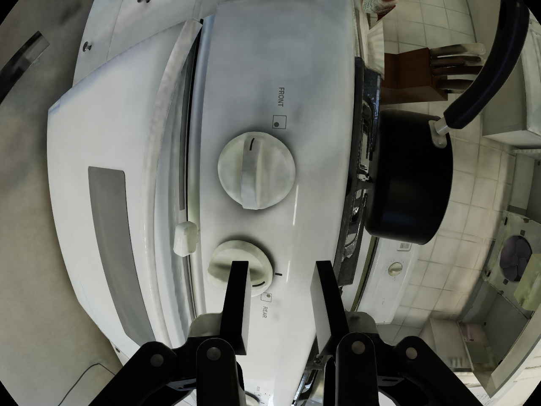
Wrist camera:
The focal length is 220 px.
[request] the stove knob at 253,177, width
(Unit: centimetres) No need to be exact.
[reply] 5
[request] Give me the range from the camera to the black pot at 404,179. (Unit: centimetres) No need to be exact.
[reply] 20
